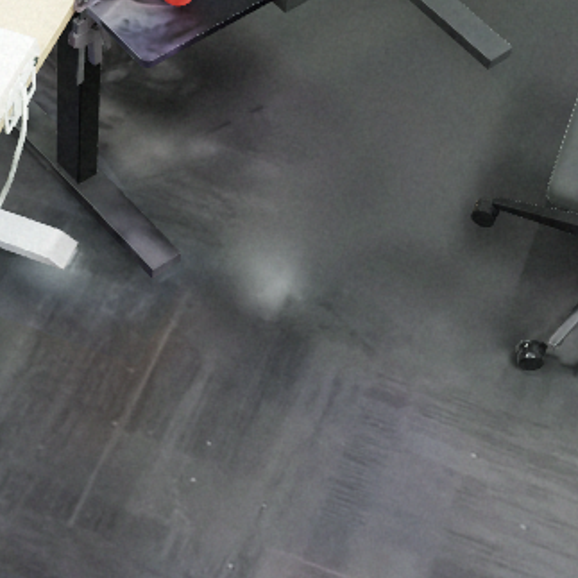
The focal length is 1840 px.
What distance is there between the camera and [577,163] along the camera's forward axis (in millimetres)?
3589

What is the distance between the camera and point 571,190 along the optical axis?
11.666 feet

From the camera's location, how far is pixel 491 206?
4.040 metres

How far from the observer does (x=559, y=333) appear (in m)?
3.815

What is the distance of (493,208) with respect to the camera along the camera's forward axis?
4031mm

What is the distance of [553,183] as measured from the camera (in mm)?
3568

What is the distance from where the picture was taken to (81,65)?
3468 millimetres

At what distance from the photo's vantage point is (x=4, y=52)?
3.160 m
